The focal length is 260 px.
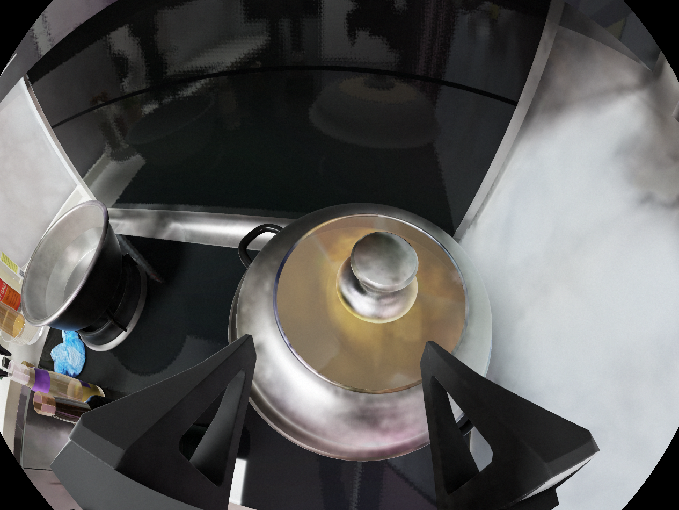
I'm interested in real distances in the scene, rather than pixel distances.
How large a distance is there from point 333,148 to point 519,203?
0.855 feet

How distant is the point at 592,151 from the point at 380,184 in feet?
0.95

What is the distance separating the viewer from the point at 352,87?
260mm

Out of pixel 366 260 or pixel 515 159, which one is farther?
pixel 515 159

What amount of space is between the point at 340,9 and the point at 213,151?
0.896ft

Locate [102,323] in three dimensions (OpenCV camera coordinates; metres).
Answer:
(-0.463, 0.134, 0.355)

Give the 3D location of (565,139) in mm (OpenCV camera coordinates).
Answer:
(237, -120, 185)

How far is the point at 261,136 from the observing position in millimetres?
328

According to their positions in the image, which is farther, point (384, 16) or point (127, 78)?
point (127, 78)

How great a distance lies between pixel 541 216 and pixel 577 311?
0.12 m

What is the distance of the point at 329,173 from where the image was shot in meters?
0.37

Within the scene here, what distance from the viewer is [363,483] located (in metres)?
0.26

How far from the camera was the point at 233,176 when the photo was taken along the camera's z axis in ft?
1.29

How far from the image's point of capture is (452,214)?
1.342 ft

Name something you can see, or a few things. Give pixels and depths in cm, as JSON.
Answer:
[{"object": "wok", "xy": [265, 229], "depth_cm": 32.2}, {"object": "black range hood", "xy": [213, 124], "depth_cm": 31.1}]

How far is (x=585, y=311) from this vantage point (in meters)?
0.16

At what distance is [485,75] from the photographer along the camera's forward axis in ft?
0.71
